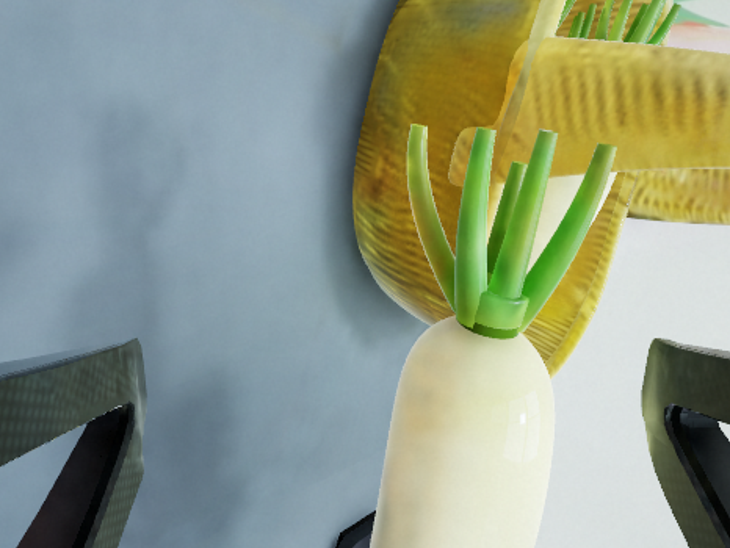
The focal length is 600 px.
measured depth of the point at <86, 315> (cm): 22
proximity winner the point at <174, 396> vs the point at <459, 523>: point at <459, 523>
deeper object, the point at <492, 384> vs the point at <152, 193>: point at <152, 193>
the point at <492, 384> distance from the point at <174, 396> (cm): 17
